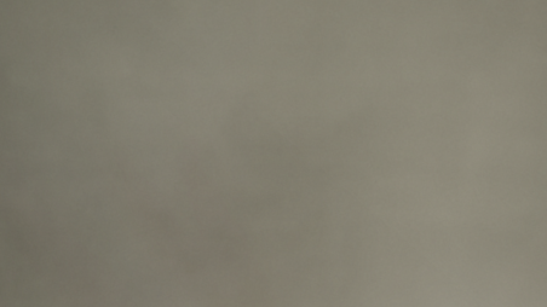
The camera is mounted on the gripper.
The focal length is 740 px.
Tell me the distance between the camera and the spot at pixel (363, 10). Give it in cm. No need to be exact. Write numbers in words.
Twelve centimetres
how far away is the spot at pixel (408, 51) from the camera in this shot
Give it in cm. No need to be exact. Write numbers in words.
Thirteen centimetres
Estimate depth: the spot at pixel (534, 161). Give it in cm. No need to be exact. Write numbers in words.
Fourteen centimetres
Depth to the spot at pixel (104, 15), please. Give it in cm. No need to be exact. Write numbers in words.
Twelve centimetres
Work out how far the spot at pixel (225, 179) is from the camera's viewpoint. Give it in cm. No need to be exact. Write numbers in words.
Fourteen centimetres
